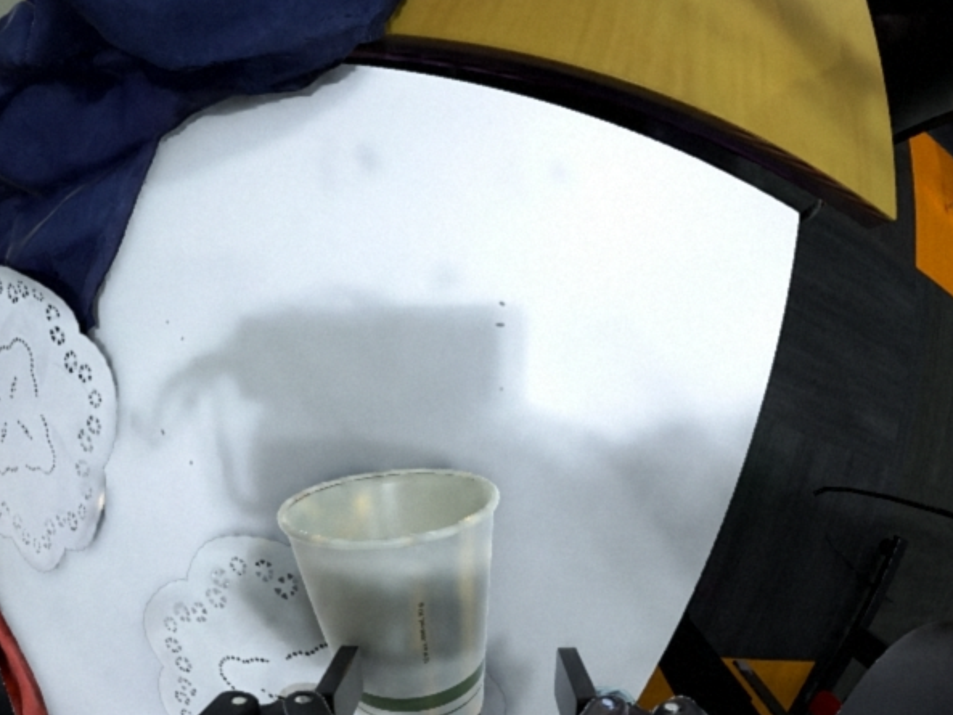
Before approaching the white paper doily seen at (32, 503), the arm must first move 32.8 cm left and 3.1 cm up.
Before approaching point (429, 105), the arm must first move 1.7 cm left and 26.3 cm up.
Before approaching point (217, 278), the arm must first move 13.3 cm left and 17.1 cm up.
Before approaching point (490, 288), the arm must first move 1.4 cm right and 15.7 cm up.
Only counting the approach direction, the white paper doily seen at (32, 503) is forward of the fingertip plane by 7.2 cm.
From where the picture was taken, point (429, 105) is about 20.8 cm away.
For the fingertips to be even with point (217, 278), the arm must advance 5.5 cm.
